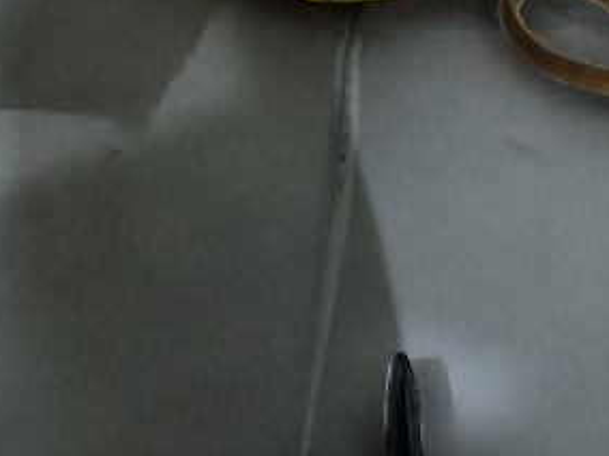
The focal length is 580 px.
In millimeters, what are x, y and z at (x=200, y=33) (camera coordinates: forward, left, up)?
(150, 28, 53)

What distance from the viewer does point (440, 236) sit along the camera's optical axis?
0.12 meters

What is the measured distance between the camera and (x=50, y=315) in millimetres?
126

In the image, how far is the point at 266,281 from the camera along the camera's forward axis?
12.0 cm

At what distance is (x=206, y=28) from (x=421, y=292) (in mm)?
91

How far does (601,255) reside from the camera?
11.3 cm

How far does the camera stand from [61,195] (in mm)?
137

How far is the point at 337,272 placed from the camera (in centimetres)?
11.9

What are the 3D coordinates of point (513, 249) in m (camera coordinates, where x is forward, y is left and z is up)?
(0.116, -0.044, -0.004)

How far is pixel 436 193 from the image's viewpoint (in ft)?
0.40

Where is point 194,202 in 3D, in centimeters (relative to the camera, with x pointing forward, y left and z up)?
(13.0, 2.5, 0.6)

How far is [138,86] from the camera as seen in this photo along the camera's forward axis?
146 mm

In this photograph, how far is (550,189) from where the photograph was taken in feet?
0.39

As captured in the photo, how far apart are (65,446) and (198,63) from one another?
0.322 feet
